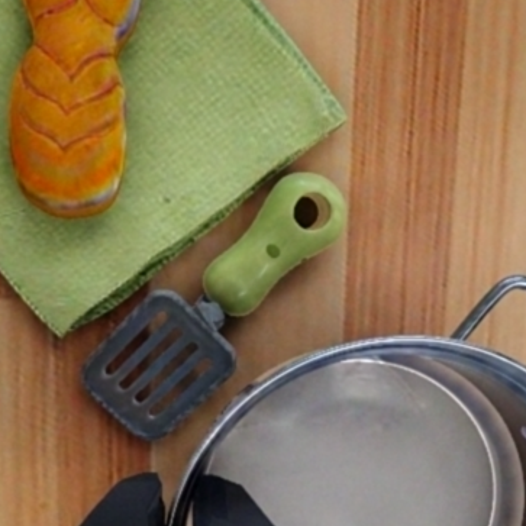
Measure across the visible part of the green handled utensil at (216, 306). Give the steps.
Physical size ~ 9.4 cm
Edges: (112, 415), (334, 184)
Size in the image = sqrt((334 - 112)**2 + (415 - 184)**2) = 320 px
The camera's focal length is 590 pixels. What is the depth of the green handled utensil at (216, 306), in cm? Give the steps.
Distance from the camera = focal length * physical size / size in the image = 590 * 9.4 / 320 = 17.3 cm
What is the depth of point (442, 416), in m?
0.159
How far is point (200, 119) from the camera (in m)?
0.168
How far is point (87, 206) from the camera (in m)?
0.157
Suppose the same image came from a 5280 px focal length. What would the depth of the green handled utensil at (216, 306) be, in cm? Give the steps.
Distance from the camera = focal length * physical size / size in the image = 5280 * 9.4 / 320 = 155.1 cm
